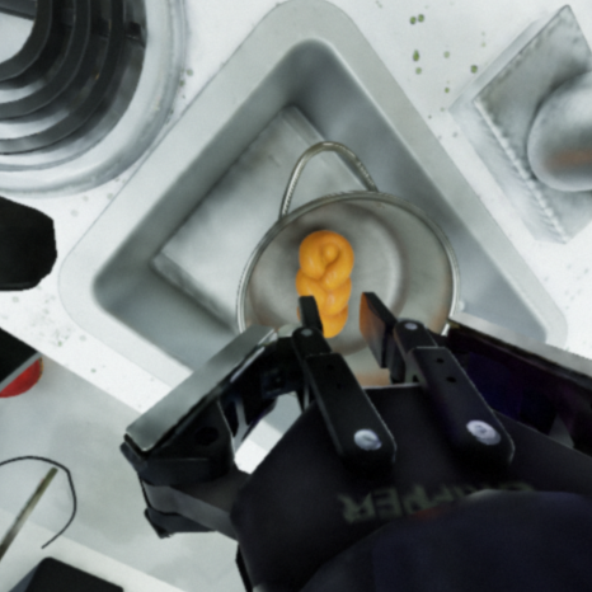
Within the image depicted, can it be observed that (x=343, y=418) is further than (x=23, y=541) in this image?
No

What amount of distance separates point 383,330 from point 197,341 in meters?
0.118

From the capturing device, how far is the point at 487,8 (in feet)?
0.483

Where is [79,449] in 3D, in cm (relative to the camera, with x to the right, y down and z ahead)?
(-55.3, 38.9, 82.2)

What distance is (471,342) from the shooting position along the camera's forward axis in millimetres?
116

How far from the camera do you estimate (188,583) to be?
104.0cm

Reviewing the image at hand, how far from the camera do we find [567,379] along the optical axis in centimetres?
9.5

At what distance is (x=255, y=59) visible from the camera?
0.137m

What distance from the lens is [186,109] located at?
0.139m

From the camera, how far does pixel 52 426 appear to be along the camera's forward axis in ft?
2.592

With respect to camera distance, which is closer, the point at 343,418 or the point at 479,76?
the point at 343,418

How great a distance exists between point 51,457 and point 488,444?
1.068m

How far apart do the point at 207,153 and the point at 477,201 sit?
0.138 meters

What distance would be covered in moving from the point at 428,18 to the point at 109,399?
0.907 meters

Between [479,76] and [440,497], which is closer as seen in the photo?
[440,497]

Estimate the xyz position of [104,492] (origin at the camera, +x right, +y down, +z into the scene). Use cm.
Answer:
(-52.0, 53.1, 87.7)

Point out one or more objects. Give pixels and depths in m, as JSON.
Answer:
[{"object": "orange toy", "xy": [316, 250], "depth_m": 0.215}]

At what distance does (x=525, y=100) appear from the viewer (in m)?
0.146
